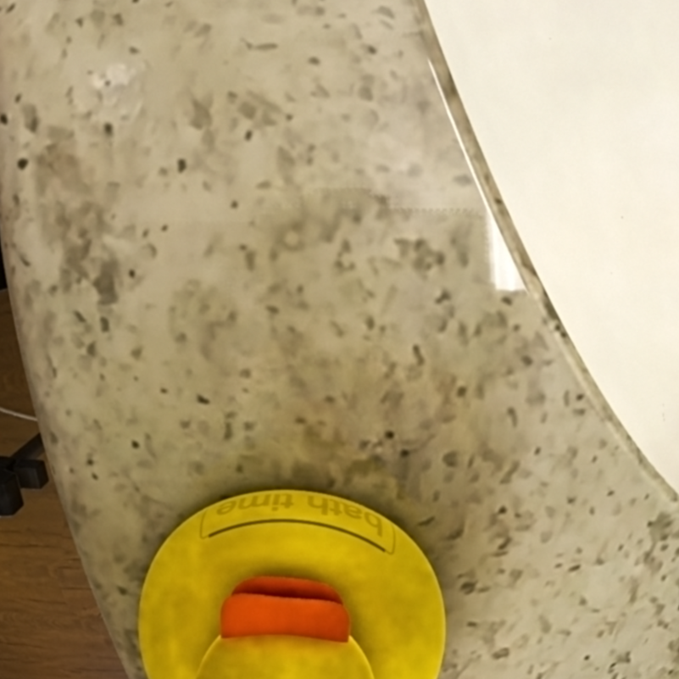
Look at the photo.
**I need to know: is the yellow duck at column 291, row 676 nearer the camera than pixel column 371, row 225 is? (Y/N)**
Y.

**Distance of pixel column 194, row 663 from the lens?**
Depth: 3.9 inches.

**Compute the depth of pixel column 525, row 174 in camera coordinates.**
Approximately 8.0 inches.

